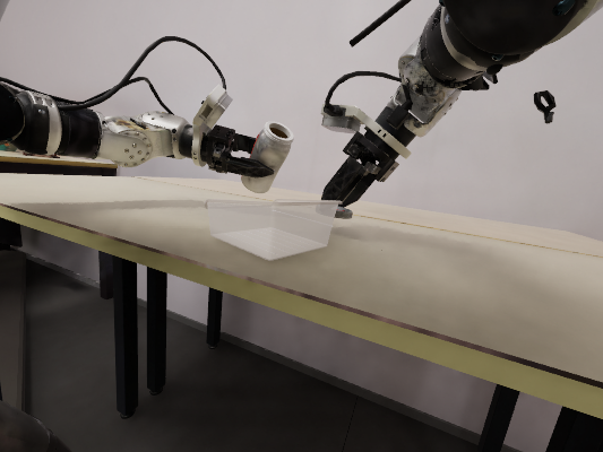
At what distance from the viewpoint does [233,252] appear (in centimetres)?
23.1

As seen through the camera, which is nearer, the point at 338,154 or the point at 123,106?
the point at 338,154

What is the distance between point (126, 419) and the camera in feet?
2.86

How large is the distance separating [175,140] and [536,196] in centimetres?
93.7

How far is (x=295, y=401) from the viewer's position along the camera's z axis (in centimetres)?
100.1

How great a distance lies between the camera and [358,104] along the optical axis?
91.0 cm

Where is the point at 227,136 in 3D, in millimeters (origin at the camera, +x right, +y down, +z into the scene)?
(-108, -132, 389)

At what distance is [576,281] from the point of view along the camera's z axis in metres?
0.26

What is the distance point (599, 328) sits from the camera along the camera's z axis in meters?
0.17

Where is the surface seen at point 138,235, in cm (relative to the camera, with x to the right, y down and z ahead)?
(-15.1, 0.9, 24.8)

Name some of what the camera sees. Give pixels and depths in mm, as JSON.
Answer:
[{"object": "clear plastic box", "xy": [291, 218], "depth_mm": 222}, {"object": "jar", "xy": [278, 148], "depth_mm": 378}]

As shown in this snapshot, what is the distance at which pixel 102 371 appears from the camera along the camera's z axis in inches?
41.37

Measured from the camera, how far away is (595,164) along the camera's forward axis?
27.12 inches

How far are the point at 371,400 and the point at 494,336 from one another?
1106 mm

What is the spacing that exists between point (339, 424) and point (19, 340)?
130.3 cm

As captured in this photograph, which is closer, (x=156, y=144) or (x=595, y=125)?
(x=156, y=144)

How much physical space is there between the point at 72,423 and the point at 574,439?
1294 mm
